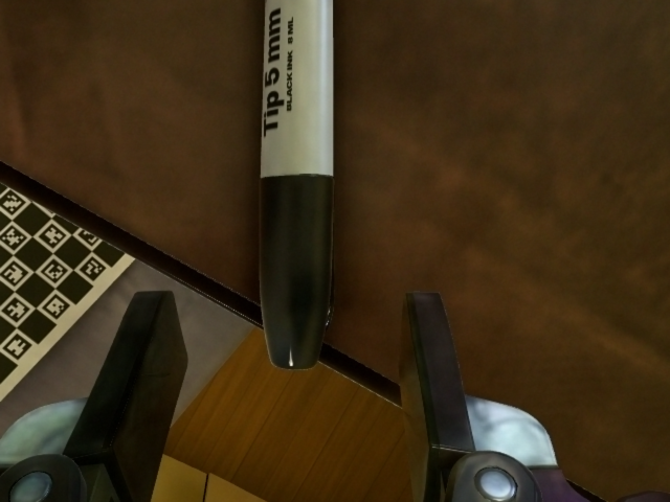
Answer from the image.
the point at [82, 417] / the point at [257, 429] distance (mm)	947
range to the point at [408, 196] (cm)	16.3
